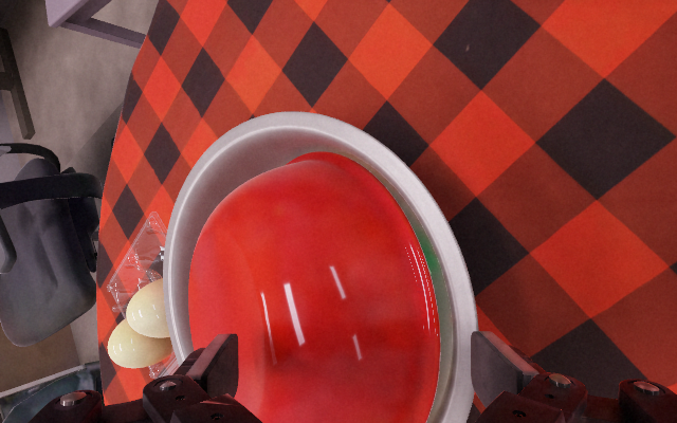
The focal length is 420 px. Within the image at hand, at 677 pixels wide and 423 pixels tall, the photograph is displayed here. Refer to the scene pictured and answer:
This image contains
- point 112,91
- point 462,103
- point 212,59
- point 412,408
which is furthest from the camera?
point 112,91

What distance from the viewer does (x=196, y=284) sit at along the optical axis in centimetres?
21.7

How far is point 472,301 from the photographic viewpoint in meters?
0.160

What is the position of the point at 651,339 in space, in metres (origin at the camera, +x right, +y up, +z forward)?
(0.141, -0.058, 0.191)

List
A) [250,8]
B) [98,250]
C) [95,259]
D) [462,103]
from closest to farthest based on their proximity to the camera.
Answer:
[462,103] → [250,8] → [98,250] → [95,259]

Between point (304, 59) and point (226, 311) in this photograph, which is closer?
point (226, 311)

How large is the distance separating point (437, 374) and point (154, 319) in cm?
21.9

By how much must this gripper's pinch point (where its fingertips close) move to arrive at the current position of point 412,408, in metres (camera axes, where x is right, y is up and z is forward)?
(0.024, -0.025, 0.002)

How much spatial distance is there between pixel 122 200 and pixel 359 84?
0.936 feet

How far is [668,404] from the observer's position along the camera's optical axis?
9.4 centimetres

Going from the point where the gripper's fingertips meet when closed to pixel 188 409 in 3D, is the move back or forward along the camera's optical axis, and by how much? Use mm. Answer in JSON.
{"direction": "back", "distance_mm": 79}

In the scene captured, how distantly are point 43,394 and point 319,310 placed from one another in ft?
6.580

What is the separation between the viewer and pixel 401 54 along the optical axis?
0.249 metres

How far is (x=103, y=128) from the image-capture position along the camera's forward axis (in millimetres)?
1831

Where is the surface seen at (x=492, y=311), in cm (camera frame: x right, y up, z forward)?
(8.3, -5.4, 22.9)

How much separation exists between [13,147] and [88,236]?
0.326 metres

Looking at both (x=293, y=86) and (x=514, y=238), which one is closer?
(x=514, y=238)

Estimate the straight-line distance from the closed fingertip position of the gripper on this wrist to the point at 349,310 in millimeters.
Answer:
21

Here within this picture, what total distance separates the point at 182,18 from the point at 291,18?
0.395 feet

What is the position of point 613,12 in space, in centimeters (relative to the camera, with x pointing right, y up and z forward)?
(12.5, 9.0, 19.2)

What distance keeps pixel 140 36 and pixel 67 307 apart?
809 mm

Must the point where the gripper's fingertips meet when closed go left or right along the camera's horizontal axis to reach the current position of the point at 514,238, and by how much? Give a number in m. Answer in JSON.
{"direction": "right", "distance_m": 0.086}

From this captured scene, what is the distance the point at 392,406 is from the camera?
0.534ft

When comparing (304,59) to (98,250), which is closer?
(304,59)

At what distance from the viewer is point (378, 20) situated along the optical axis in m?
0.257

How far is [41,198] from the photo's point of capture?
0.919 meters

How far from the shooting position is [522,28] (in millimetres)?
213
